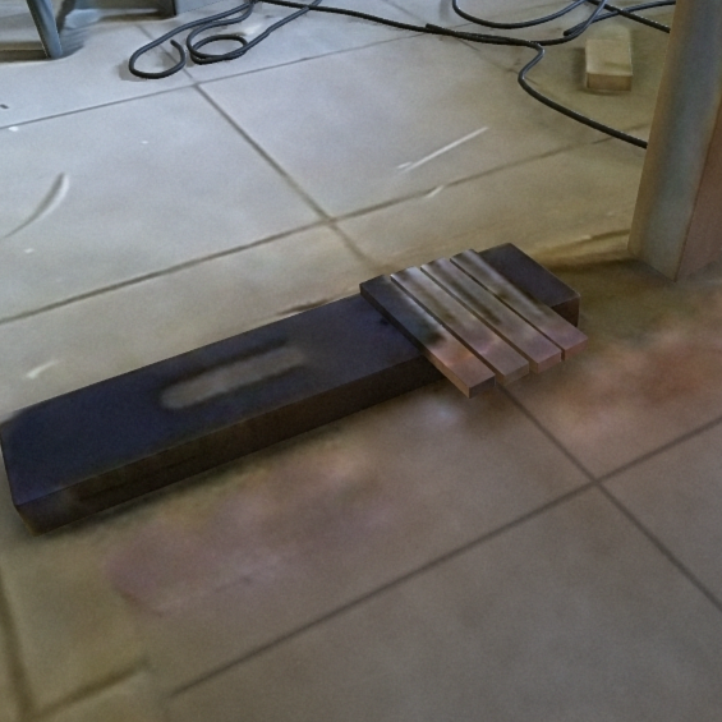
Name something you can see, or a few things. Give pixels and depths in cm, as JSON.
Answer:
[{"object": "dark slotted block", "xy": [120, 436], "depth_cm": 46.5}]

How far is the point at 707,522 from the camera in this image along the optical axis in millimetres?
455

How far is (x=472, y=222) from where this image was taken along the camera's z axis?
687 mm

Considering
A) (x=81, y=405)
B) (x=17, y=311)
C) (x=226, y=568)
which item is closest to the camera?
(x=226, y=568)

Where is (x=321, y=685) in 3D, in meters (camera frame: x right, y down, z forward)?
(-0.019, 0.157, 0.383)

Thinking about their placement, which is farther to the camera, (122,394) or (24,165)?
(24,165)

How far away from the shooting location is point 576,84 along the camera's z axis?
0.894m

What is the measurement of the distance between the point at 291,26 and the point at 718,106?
653 mm

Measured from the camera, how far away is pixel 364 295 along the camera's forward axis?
1.835ft

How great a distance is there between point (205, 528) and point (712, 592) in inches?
10.93

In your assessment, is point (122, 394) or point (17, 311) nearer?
point (122, 394)

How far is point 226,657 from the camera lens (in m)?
0.394

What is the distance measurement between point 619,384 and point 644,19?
678mm

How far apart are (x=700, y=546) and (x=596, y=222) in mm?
329

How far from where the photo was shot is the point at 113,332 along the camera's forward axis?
580 millimetres

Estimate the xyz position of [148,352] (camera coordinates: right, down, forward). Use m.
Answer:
(-0.150, -0.006, 0.564)

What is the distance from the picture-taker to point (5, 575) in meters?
0.429

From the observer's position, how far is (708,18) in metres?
0.510
